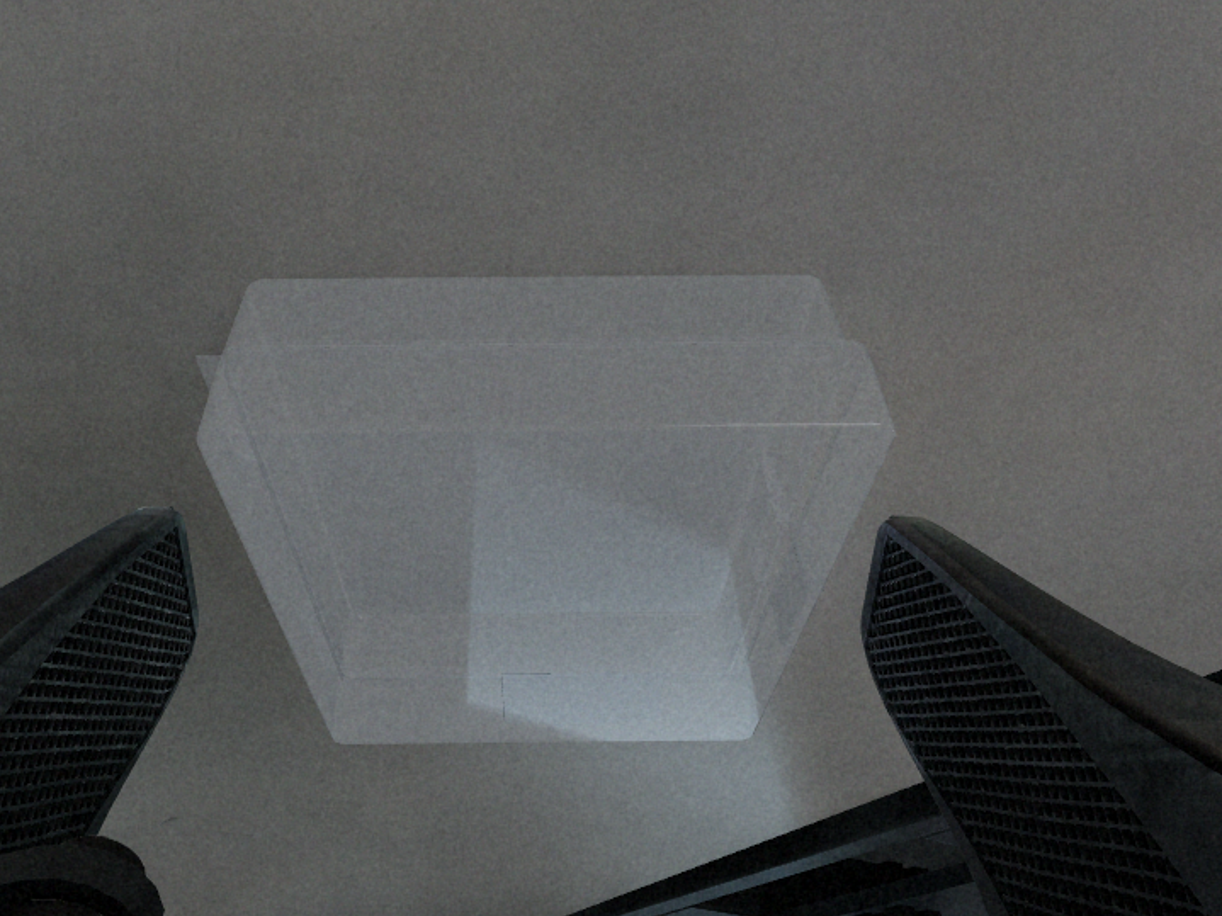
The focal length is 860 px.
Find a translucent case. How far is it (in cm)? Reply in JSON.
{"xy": [347, 435], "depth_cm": 10.9}
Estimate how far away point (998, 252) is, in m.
0.130
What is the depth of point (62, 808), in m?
0.093
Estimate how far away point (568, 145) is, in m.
0.116
